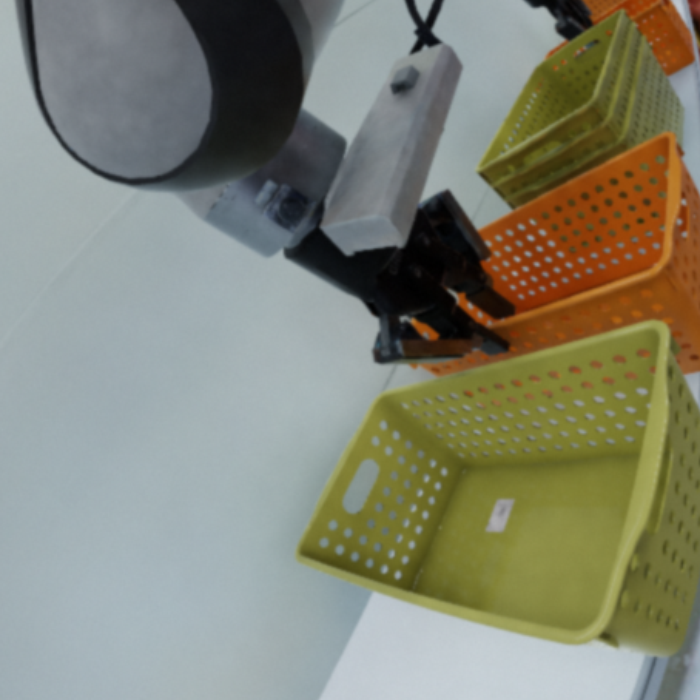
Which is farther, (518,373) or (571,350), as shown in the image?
(518,373)

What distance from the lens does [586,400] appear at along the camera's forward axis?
0.991 feet

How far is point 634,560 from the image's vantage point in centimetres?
26.6

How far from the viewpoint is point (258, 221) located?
264 millimetres

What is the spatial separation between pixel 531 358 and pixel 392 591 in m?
0.162

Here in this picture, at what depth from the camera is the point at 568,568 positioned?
305 millimetres

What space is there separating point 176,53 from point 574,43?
640mm

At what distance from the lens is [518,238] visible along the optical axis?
488 mm

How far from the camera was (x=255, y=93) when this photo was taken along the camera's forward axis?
0.428 ft

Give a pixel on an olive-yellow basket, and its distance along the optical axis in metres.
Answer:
(619,504), 0.304 metres

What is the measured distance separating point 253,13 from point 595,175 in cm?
36.4

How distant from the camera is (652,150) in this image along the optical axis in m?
0.335

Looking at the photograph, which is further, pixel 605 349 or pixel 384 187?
pixel 605 349

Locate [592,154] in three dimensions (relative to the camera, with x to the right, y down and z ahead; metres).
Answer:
(0.218, -0.175, 0.402)

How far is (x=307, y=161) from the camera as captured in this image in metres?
0.254

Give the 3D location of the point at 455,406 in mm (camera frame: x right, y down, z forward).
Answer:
(82, 45, 394)

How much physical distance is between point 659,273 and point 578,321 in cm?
7.8

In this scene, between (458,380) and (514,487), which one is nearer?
(458,380)
